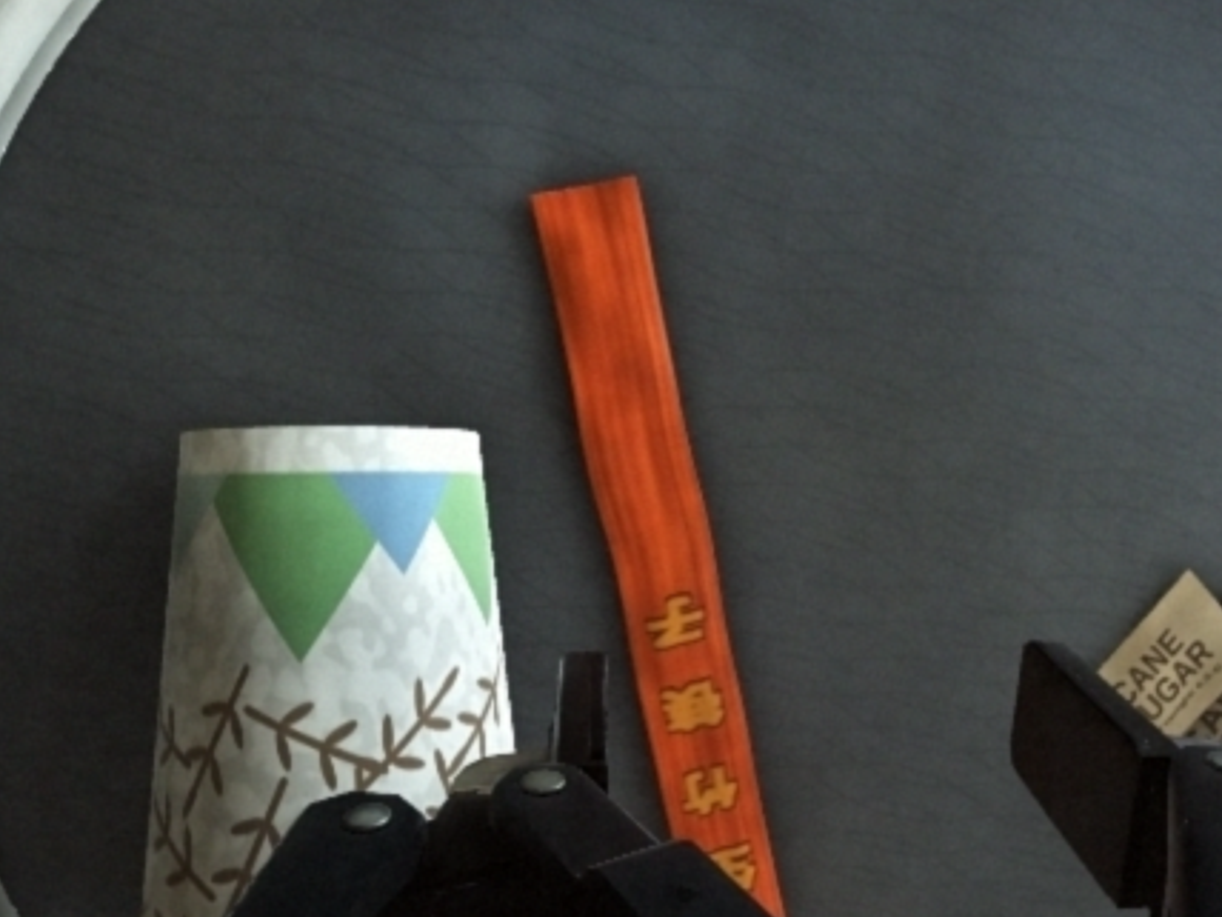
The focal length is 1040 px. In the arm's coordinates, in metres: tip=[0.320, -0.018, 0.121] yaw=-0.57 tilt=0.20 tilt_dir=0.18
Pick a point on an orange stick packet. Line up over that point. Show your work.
Orange stick packet: pixel (655, 507)
Where the gripper would land: (675, 564)
Error right in the picture ≈ -0.005 m
Error up in the picture ≈ 0.015 m
Picture right, in the arm's axes = (cos(yaw), sin(yaw)) = (cos(-0.57), sin(-0.57)) = (0.842, -0.540)
Picture up, in the arm's axes = (-sin(yaw), cos(yaw)) = (0.540, 0.842)
Move = error right × picture right + error up × picture up = -0.005 × (0.842, -0.540) + 0.015 × (0.540, 0.842) = (0.004, 0.015) m
Target = tip + move = (0.320, -0.018) + (0.004, 0.015) = (0.324, -0.003) m
Length of the move = √(0.004² + 0.015²) = 0.016 m
Already lined up (within 0.02 m)? 0.016 < 0.02, so yes
